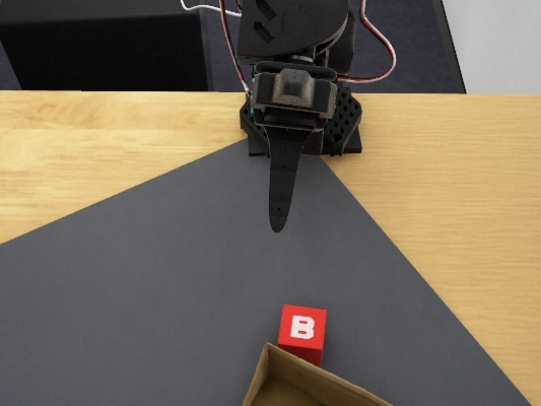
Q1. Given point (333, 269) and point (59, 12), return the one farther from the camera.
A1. point (59, 12)

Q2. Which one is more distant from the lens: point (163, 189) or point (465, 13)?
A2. point (465, 13)

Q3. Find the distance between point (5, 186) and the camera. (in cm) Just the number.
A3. 52.4

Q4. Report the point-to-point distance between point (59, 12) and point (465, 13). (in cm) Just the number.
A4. 100.0

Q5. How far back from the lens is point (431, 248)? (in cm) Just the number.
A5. 48.4

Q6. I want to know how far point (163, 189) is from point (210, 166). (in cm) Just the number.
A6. 4.6

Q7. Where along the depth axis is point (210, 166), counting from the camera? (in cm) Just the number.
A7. 53.2

